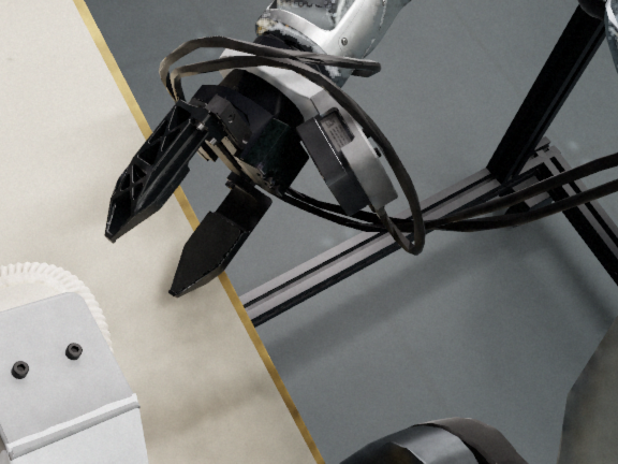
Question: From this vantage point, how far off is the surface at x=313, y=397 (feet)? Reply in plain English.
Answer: It's roughly 4.4ft from the lens.

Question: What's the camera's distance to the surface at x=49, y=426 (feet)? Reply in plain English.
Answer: It's 0.9ft away.

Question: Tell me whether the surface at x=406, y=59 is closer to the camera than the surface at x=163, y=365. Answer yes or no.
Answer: No.

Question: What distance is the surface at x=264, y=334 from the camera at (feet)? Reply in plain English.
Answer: Roughly 4.5ft from the viewpoint.

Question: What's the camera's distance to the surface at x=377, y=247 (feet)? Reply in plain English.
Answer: Somewhere near 4.4ft.

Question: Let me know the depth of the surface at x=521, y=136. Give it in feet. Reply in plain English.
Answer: Looks like 4.4ft.

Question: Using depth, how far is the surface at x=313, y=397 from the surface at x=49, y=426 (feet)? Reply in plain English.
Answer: It's about 3.5ft.

